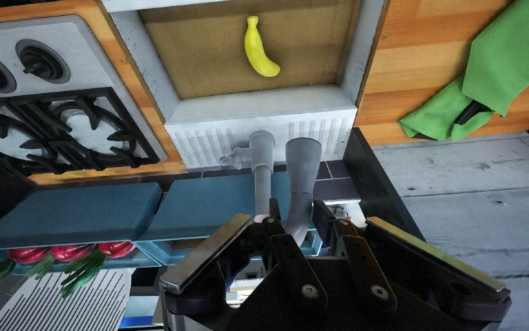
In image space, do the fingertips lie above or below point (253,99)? In the picture, the fingertips are below point (253,99).
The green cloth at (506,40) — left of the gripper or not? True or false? False.
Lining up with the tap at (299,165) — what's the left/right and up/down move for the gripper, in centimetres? Right: 1 centimetre; up: 4 centimetres.
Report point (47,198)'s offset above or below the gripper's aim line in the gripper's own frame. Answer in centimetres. You'd move 6 centimetres down.
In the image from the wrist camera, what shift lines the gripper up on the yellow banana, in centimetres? Left: 3 centimetres; up: 17 centimetres.
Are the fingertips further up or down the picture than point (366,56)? The fingertips are further down in the picture.
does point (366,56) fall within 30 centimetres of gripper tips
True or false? True.
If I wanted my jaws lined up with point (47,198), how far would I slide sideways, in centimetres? Left: 41 centimetres.
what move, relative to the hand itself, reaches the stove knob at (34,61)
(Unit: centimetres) Left: 29 centimetres; up: 14 centimetres; forward: 9 centimetres.
